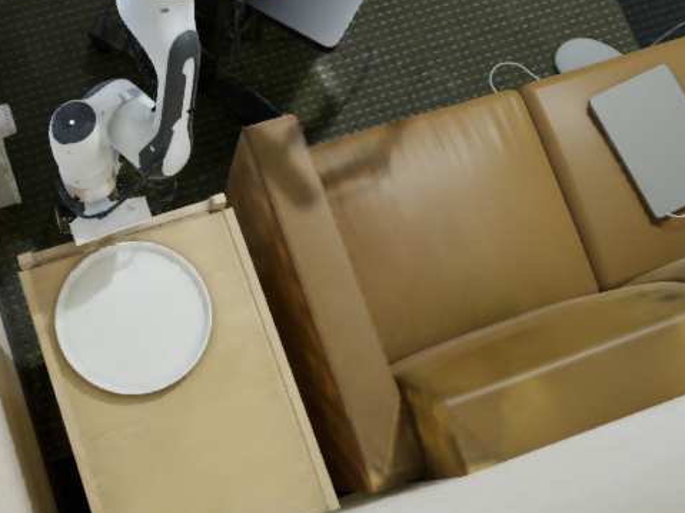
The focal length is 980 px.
Comparing the white plate located at (117, 330) with the laptop located at (632, 125), the nearer to the camera is the white plate.
The distance from the laptop located at (632, 125) to the white plate located at (117, 330) is 1.25 metres.
The real width of the white plate located at (117, 330) is about 0.27 metres.
